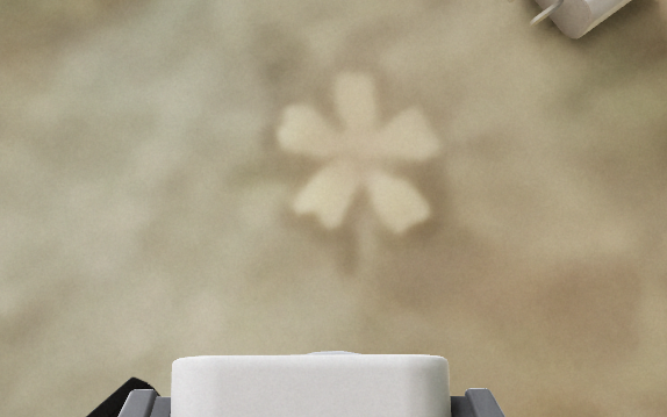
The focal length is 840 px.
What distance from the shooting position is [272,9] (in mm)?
341

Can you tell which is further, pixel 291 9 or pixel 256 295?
pixel 291 9

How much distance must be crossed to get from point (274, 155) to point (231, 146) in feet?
0.056

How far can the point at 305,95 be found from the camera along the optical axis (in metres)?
0.333

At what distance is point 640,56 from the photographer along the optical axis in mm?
342

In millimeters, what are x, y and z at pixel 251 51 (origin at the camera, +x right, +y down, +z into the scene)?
(-33, -63, 336)

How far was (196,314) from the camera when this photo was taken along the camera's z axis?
0.310 meters

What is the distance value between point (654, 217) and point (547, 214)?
0.134 ft

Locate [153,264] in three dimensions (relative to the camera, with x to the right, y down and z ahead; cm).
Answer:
(-6.8, 2.1, 31.4)

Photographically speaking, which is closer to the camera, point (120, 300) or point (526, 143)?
point (120, 300)

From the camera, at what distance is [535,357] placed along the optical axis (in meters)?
0.311

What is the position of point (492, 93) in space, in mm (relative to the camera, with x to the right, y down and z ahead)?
(63, -45, 336)

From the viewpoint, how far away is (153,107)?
1.079 ft

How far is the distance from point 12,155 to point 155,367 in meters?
0.100

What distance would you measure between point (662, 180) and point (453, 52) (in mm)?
95

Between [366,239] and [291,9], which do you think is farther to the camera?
[291,9]

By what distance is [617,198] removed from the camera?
32.7cm

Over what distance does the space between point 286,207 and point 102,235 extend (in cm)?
7.1

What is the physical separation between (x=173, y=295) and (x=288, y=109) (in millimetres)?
85

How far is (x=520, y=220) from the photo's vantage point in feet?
1.062

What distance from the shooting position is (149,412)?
123 mm
